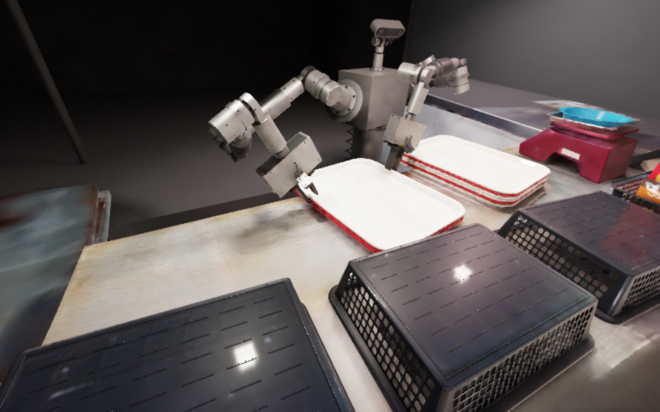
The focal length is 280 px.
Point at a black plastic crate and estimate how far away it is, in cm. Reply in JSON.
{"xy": [493, 305], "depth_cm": 42.6}
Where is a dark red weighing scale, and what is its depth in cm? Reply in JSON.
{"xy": [608, 160], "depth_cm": 101.3}
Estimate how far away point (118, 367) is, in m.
0.320
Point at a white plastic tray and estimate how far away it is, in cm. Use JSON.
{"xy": [521, 174], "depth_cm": 96.9}
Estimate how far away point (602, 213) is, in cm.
68.5
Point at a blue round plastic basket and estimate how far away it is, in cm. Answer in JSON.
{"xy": [594, 116], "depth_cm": 115.1}
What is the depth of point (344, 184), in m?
0.911
